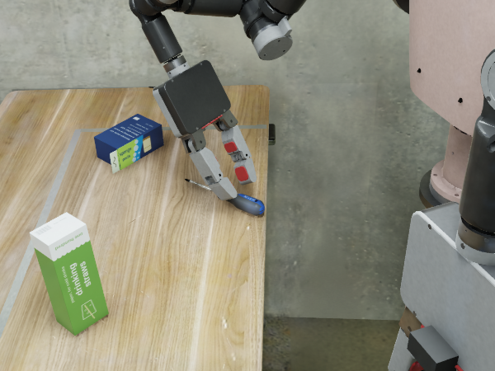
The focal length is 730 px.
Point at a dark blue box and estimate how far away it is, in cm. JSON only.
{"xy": [120, 152], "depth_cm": 167.1}
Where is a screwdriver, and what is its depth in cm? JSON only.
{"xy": [253, 209], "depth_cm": 149.2}
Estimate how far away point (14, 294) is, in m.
1.372
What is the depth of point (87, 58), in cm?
200.4
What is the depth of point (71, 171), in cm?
170.7
